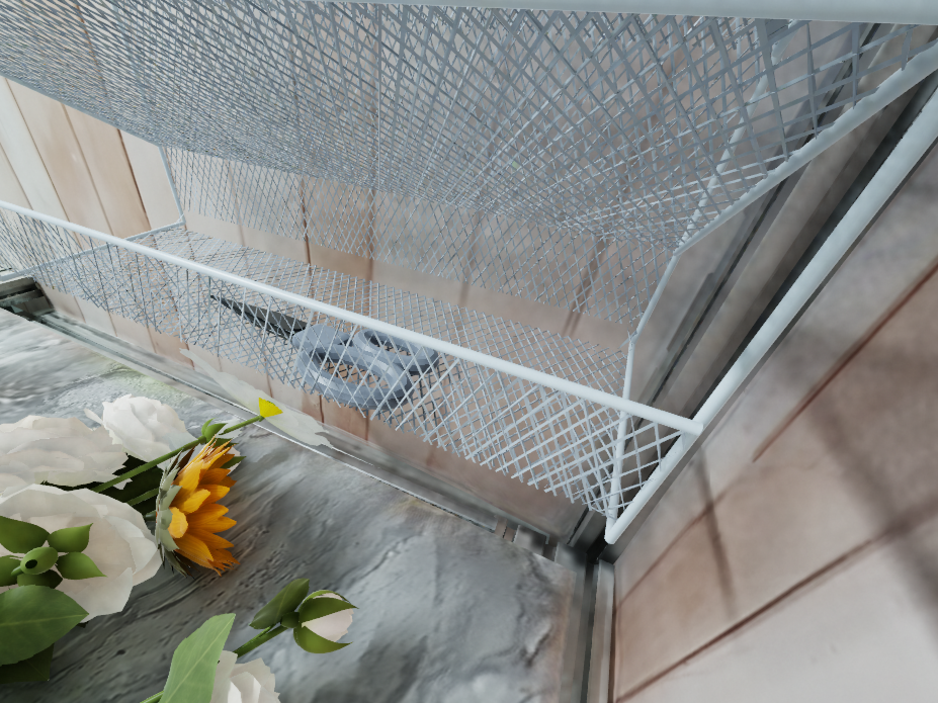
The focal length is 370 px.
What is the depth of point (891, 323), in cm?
11.0
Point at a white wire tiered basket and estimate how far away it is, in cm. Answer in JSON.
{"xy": [930, 127], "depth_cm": 4.5}
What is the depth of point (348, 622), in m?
0.17
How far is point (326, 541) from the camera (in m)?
0.24
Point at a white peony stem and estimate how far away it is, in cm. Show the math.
Location: (25, 456)
Opposite edges: (43, 416), (58, 484)
Size in pixels = sqrt((58 - 43)**2 + (484 - 416)**2) = 70 px
Real size ~ 3.7 cm
Distance from the camera = focal length * real size / size in pixels = 370 * 3.7 / 70 = 19.6 cm
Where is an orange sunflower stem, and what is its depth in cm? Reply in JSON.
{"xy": [183, 487], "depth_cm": 18.9}
